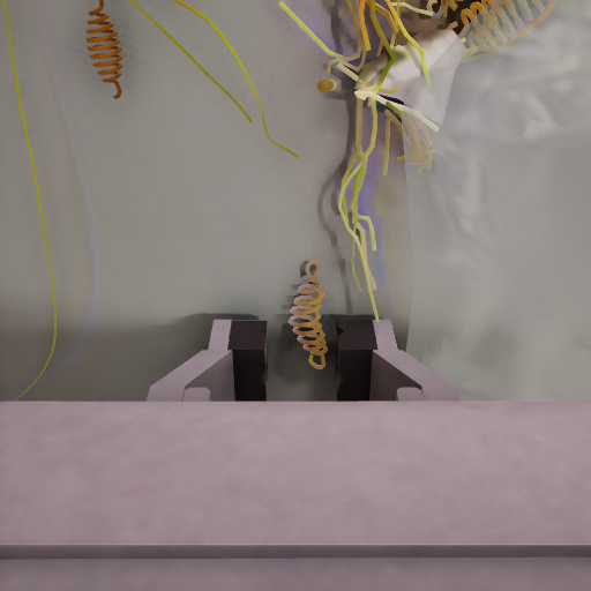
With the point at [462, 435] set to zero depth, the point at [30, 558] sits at -2.1 centimeters.
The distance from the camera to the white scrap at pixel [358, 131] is 16.3 centimeters.
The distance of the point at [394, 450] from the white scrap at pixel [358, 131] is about 7.6 centimeters.
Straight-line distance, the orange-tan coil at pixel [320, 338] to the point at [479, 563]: 8.8 centimeters.
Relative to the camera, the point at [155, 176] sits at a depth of 17.3 centimeters.
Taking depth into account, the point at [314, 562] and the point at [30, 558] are 4.5 centimeters apart.
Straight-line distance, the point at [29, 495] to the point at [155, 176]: 8.5 centimeters.
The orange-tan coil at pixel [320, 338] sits 18.9 centimeters from the camera.
